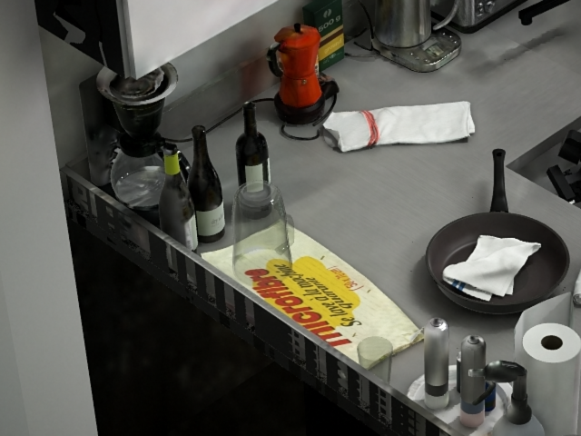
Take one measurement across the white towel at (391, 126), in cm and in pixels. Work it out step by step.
Actual span ≈ 36.0 cm
Edges: (323, 133), (472, 119)
Span in pixels = √((472 - 323)² + (133 - 119)²) = 150 px
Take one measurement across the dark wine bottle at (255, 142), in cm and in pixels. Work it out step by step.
Actual span ≈ 6.9 cm
Edges: (236, 144), (266, 142)
Span in pixels = √((266 - 236)² + (144 - 142)²) = 30 px
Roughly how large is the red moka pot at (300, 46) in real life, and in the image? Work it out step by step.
Actual span ≈ 19.8 cm
Edges: (293, 25), (293, 106)
Span in pixels = 106 - 25 = 81 px
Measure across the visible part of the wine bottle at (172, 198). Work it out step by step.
Actual span ≈ 7.2 cm
Edges: (159, 200), (191, 197)
Span in pixels = √((191 - 159)² + (200 - 197)²) = 32 px
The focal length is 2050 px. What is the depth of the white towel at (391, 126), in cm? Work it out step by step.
Depth = focal length · actual span / span in pixels = 2050 · 36.0 / 150 = 492.0 cm
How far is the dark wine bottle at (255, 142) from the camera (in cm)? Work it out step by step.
Depth = focal length · actual span / span in pixels = 2050 · 6.9 / 30 = 471.5 cm
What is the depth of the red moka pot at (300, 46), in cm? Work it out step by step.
Depth = focal length · actual span / span in pixels = 2050 · 19.8 / 81 = 501.1 cm
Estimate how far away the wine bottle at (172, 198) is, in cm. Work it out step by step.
Depth = focal length · actual span / span in pixels = 2050 · 7.2 / 32 = 461.2 cm
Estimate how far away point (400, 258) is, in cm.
456.5
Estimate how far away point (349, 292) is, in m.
4.473
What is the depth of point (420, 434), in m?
4.114
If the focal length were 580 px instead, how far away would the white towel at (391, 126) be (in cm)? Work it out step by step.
Depth = focal length · actual span / span in pixels = 580 · 36.0 / 150 = 139.2 cm
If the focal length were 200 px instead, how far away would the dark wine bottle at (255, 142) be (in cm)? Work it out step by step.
Depth = focal length · actual span / span in pixels = 200 · 6.9 / 30 = 46.0 cm
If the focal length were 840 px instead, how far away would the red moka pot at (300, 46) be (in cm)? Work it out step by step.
Depth = focal length · actual span / span in pixels = 840 · 19.8 / 81 = 205.3 cm
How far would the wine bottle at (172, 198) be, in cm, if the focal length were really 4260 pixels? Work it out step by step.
Depth = focal length · actual span / span in pixels = 4260 · 7.2 / 32 = 958.5 cm
